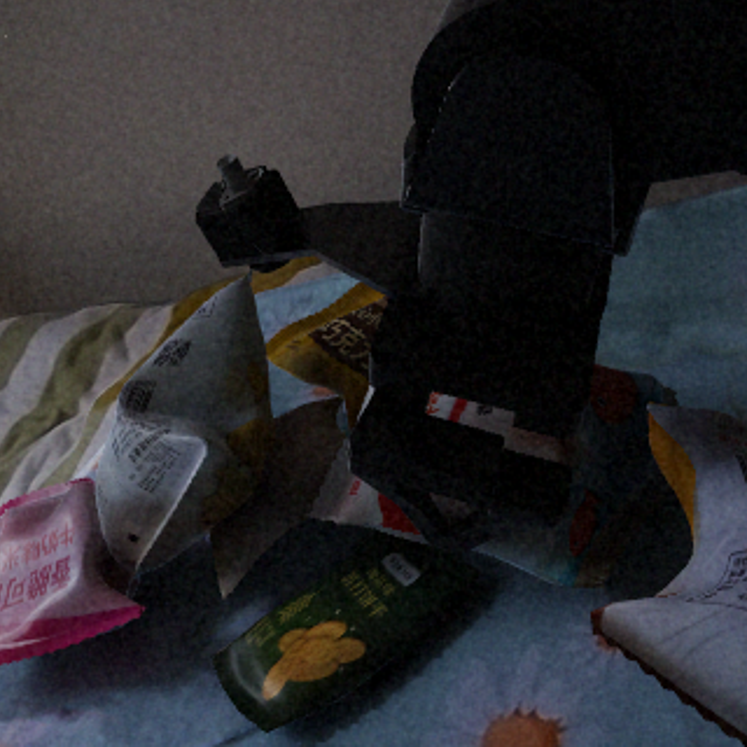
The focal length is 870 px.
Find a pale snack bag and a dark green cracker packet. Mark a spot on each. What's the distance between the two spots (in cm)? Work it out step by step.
Pale snack bag: pixel (176, 472), depth ≈ 34.6 cm
Dark green cracker packet: pixel (281, 652), depth ≈ 33.1 cm
Difference across the image ≈ 7.8 cm
Depth difference = 34.6 − 33.1 = 1.5 cm
Total distance = √(difference across the image² + depth difference²) = √(7.8² + 1.5²) = 7.9 cm
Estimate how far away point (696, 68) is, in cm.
18.9
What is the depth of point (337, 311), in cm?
47.9
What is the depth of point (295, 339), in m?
0.461
